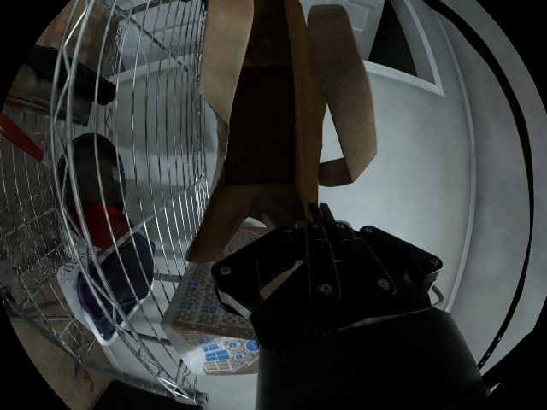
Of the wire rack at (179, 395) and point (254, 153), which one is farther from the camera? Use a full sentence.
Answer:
From the camera's viewpoint, the farther of point (254, 153) and the wire rack at (179, 395) is point (254, 153).
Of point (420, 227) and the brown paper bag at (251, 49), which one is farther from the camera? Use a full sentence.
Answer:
From the camera's viewpoint, the farther of the brown paper bag at (251, 49) and point (420, 227) is point (420, 227).
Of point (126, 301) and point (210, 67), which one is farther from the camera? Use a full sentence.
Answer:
From the camera's viewpoint, the farther of point (210, 67) and point (126, 301) is point (126, 301).
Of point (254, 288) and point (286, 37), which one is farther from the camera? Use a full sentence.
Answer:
From the camera's viewpoint, the farther of point (286, 37) and point (254, 288) is point (286, 37).
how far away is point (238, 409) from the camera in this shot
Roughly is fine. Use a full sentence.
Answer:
In camera coordinates, point (238, 409) has a depth of 82 centimeters.
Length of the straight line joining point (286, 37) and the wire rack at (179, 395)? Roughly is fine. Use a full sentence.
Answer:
The segment joining point (286, 37) and the wire rack at (179, 395) has a length of 65 centimeters.
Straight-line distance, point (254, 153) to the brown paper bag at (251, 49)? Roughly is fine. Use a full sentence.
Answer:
The actual distance between point (254, 153) and the brown paper bag at (251, 49) is close to 27 centimeters.
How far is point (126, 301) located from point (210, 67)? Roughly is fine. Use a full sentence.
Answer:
The distance separating point (126, 301) and point (210, 67) is roughly 49 centimeters.
